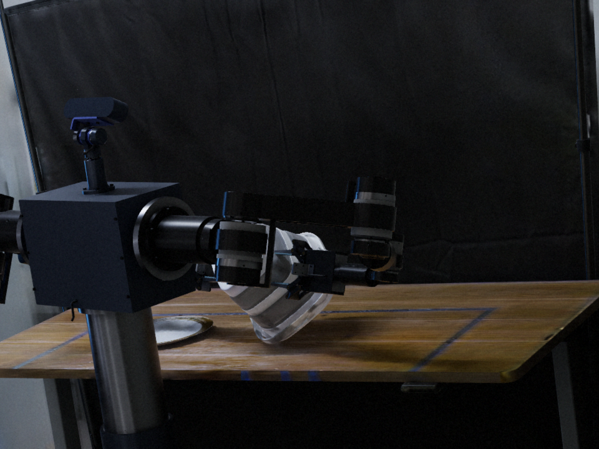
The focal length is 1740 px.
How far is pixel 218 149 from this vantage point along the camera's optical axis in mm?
4637

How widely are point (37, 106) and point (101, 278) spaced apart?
1452 millimetres

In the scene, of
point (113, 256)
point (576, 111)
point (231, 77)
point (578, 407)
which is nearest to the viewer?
point (113, 256)

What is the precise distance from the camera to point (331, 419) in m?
4.613

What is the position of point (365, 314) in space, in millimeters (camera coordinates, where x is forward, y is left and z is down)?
(4205, -158, 217)

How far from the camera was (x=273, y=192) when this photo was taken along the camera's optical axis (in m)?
4.582

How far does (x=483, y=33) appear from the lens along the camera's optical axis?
14.020 feet

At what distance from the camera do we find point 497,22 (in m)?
4.259

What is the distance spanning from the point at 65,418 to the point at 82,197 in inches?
48.66

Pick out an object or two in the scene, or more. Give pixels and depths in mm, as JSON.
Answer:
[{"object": "plate", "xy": [189, 327], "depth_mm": 4310}]

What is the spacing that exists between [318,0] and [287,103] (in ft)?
0.924

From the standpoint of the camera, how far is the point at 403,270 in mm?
4469

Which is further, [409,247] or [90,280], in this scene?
[409,247]

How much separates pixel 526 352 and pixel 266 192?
1.122 m

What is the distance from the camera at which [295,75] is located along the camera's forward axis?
4.488m

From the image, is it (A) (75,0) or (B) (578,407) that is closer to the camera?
(B) (578,407)

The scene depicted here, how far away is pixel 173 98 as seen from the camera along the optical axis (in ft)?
15.255

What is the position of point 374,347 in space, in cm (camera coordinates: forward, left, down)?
(390.0, -16.8, 27.4)
